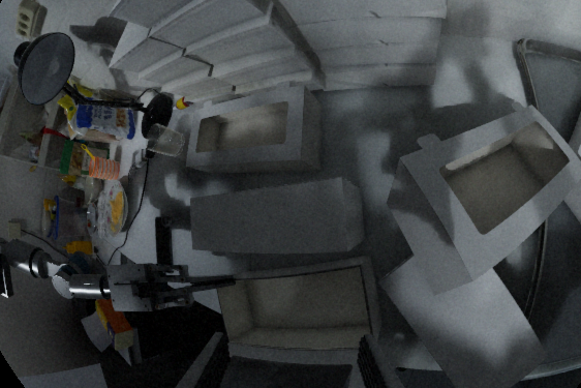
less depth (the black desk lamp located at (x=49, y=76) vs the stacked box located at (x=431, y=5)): The stacked box.
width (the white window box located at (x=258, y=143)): 5.6 inches.
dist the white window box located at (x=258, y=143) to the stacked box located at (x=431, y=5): 12.4 inches.
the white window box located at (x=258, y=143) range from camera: 14.8 inches.
